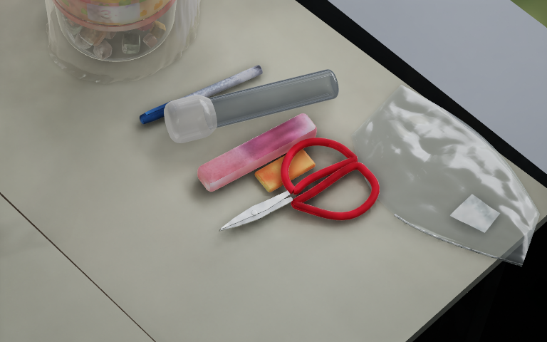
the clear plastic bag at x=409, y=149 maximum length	0.7 feet
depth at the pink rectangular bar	5.4 feet
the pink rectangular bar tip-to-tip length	0.4 feet
